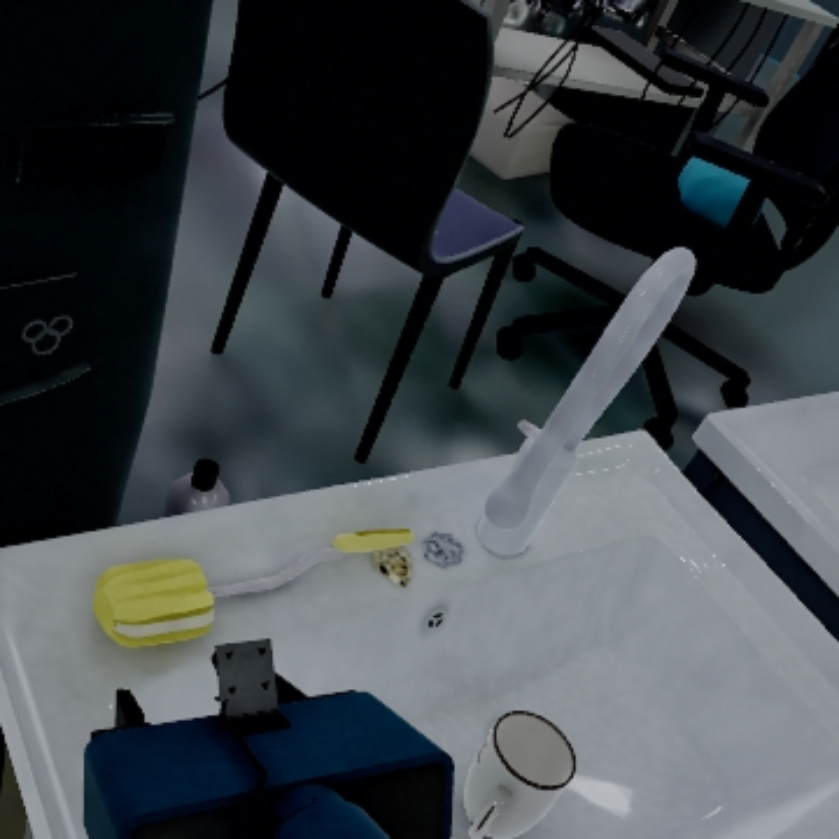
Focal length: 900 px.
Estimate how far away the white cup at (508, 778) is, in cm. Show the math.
Real size ≈ 7.4 cm
Edges: (475, 756), (550, 806)
Size in pixels = sqrt((550 - 475)^2 + (806 - 756)^2) = 90 px
Depth = focal length * real size / size in pixels = 900 * 7.4 / 90 = 74.0 cm
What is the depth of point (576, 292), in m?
2.377
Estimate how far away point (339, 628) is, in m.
0.728
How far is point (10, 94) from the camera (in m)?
0.587
